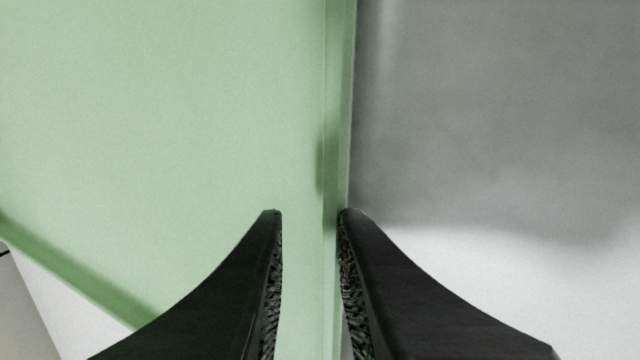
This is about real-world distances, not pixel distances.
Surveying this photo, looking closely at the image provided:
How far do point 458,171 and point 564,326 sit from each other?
2.07 inches

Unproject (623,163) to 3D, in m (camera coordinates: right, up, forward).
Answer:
(0.067, 0.004, 0.086)

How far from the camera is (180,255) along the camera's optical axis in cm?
20.3

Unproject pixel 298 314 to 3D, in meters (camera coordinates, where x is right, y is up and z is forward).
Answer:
(-0.009, -0.058, 0.168)

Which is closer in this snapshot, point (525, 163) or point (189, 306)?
point (189, 306)

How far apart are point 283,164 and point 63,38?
0.429ft

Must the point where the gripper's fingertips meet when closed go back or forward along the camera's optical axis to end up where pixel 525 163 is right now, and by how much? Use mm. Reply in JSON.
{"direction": "back", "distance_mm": 23}

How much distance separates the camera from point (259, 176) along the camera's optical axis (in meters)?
0.147

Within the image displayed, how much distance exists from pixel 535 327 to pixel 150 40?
0.165 meters

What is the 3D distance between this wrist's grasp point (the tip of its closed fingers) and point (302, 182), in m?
0.023

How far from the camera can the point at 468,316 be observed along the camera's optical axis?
0.065 metres

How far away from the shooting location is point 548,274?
105 millimetres

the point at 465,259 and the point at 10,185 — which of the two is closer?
the point at 465,259

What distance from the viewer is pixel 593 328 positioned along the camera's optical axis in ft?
0.341

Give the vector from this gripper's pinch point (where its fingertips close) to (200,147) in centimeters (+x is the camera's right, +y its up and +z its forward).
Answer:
(-4.7, 2.9, 3.9)

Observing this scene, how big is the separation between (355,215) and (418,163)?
0.079 feet

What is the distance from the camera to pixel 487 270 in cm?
11.4

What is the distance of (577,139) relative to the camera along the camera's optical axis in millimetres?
89

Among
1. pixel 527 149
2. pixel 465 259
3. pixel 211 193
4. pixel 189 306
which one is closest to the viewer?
pixel 189 306

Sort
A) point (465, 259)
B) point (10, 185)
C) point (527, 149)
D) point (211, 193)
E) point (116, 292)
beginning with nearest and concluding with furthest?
point (527, 149) → point (465, 259) → point (211, 193) → point (116, 292) → point (10, 185)

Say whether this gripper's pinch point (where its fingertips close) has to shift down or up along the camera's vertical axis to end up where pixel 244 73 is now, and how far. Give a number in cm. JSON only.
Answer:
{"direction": "up", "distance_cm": 5.2}

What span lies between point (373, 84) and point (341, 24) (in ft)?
0.077

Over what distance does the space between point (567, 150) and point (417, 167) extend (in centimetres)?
3.7

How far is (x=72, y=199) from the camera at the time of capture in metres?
0.250

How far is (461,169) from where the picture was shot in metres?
0.106

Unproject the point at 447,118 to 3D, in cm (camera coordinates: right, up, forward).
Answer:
(3.4, 1.6, 10.3)

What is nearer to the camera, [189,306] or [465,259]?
[189,306]
